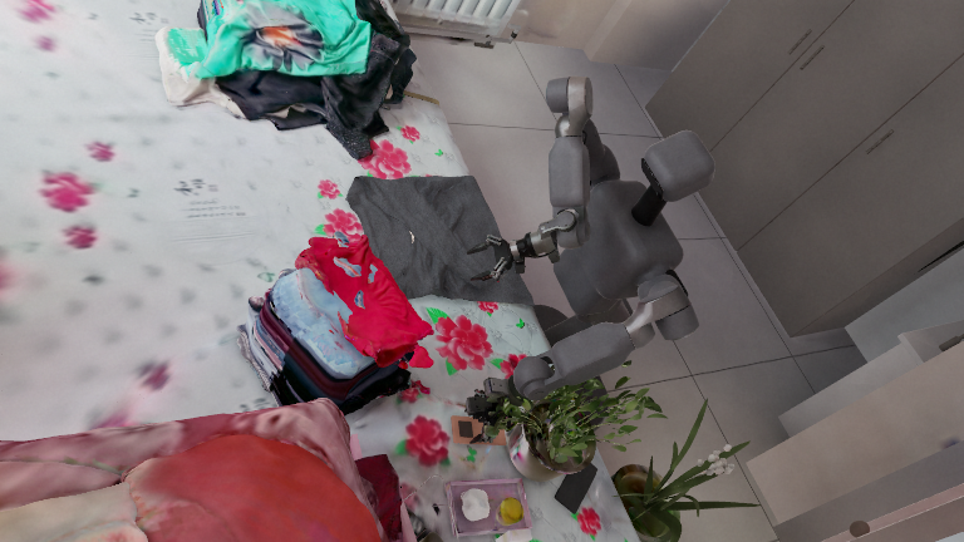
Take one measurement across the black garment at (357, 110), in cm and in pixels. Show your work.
Real size ≈ 32.8 cm
Edges: (354, 157), (362, 60)
Size in pixels = √((362 − 354)² + (157 − 60)²) = 97 px
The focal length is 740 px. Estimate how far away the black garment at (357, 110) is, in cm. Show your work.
Distance = focal length × real size / size in pixels = 740 × 32.8 / 97 = 250.2 cm
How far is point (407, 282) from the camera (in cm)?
216.9
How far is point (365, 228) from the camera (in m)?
2.236
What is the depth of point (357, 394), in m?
1.795
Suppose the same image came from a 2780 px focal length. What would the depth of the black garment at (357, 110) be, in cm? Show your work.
Distance = focal length × real size / size in pixels = 2780 × 32.8 / 97 = 940.0 cm
